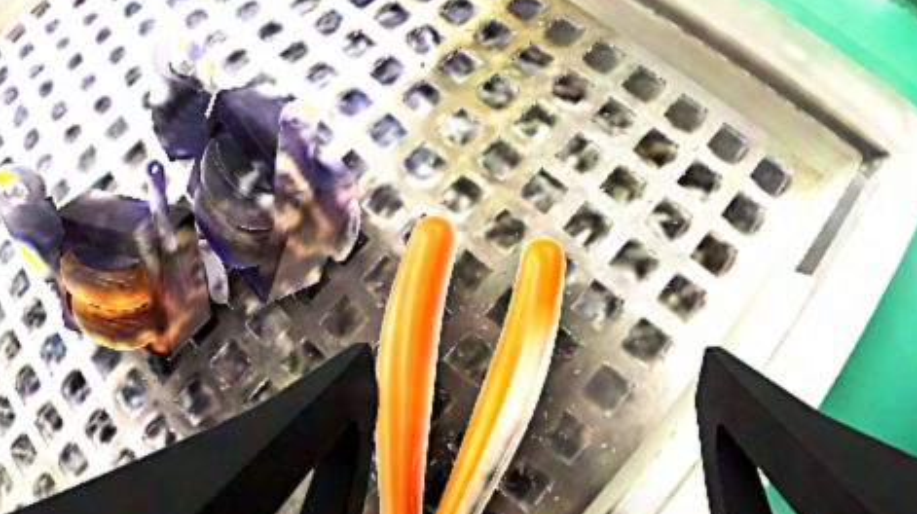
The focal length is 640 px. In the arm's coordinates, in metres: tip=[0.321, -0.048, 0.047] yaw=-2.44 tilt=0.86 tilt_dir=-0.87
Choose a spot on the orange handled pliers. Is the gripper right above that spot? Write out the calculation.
Orange handled pliers: at (536, 331)
Going straight down, the gripper lands at: (537, 399)
Error right in the picture ≈ 0.000 m
Error up in the picture ≈ 0.016 m
Picture right, in the arm's axes = (cos(yaw), sin(yaw)) = (cos(-2.44), sin(-2.44)) = (-0.764, -0.645)
Picture up, in the arm's axes = (-sin(yaw), cos(yaw)) = (0.645, -0.764)
Move = error right × picture right + error up × picture up = 0.000 × (-0.764, -0.645) + 0.016 × (0.645, -0.764) = (0.010, -0.012) m
Target = tip + move = (0.321, -0.048) + (0.010, -0.012) = (0.331, -0.060) m
Distance to move = √(0.010² + (-0.012)²) = 0.016 m
Lined up (within 0.02 m)? 0.016 < 0.02, so yes
